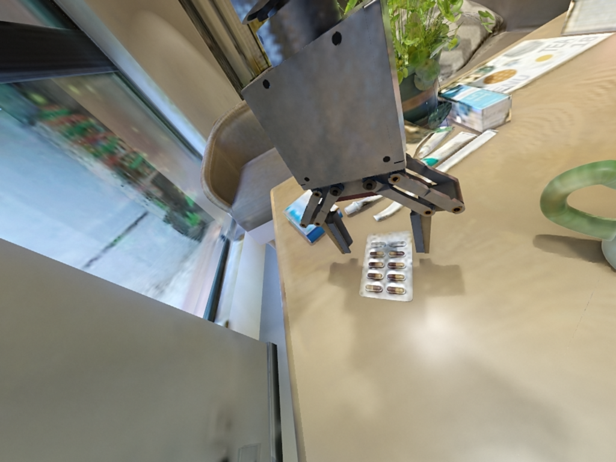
Which sits in front relative to the camera, the pill blister card @ <387, 273> or the green potted plant @ <412, 73>?
1. the pill blister card
2. the green potted plant
Answer:
1
Do you think the point at <411, 267> or the white wrapped straw @ <478, 142> is closer to the camera?
1. the point at <411, 267>
2. the white wrapped straw @ <478, 142>
Answer:
1
Which one is more distant from the lens: the point at <336, 180> or the white printed sheet @ <538, 62>?
1. the white printed sheet @ <538, 62>
2. the point at <336, 180>
Answer:
1
camera to the point at <329, 91> longer than camera to the point at <412, 75>?
1. Yes
2. No
Answer:
2
What is the distance between the camera and the point at <431, 70>?
1. 5.0 inches
2. 8.1 inches
3. 3.1 inches
4. 13.2 inches
Answer:
4
Taking 8 inches as the threshold, is the tube @ <432, 142> beyond it from the camera?
1. Yes
2. No
Answer:
1
Judging from the image, how far is the white wrapped straw @ <478, 142> from the point at <412, 75>?
1. 3.0 inches
2. 6.6 inches
3. 1.4 inches
Answer:
2
